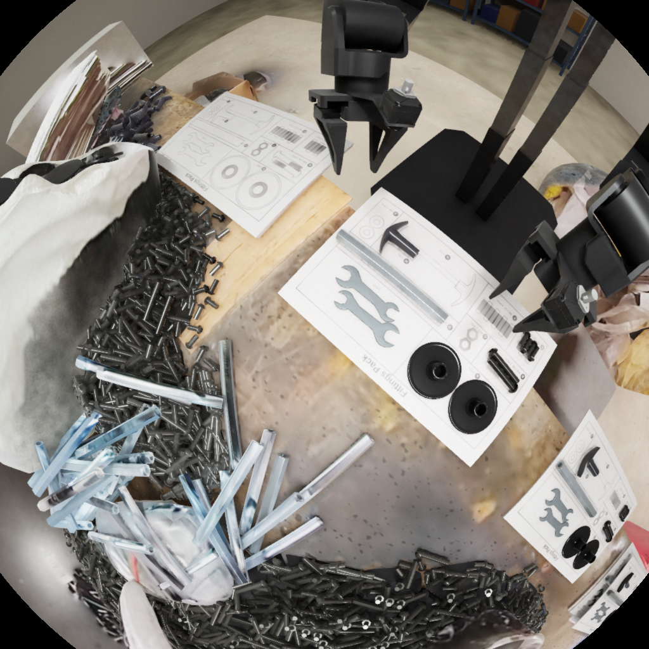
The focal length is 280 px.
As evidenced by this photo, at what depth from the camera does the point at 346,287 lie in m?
0.38

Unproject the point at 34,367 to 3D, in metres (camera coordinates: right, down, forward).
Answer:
(-0.376, 0.056, 0.223)

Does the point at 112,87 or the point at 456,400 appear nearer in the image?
the point at 456,400

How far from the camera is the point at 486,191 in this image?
0.84 metres

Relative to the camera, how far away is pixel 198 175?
427 mm

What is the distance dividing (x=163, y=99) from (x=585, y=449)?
1209mm

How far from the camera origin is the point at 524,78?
0.32 m

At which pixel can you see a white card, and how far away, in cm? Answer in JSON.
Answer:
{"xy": [229, 137], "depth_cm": 43.3}

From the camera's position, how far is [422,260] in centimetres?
37.1

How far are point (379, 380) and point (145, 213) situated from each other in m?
0.46

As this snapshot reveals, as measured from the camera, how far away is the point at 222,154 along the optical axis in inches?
16.81

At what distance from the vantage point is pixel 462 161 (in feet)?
2.86

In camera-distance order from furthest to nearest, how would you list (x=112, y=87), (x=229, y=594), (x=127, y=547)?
(x=112, y=87), (x=229, y=594), (x=127, y=547)

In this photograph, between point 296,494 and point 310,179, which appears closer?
point 296,494

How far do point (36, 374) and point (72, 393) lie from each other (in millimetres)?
87

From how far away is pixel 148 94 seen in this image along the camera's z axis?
0.52 metres

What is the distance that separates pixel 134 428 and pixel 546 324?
1.624ft

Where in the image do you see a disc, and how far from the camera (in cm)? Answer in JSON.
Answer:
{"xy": [431, 374], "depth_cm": 33.0}

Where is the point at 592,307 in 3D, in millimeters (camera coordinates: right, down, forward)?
(254, -16, 180)
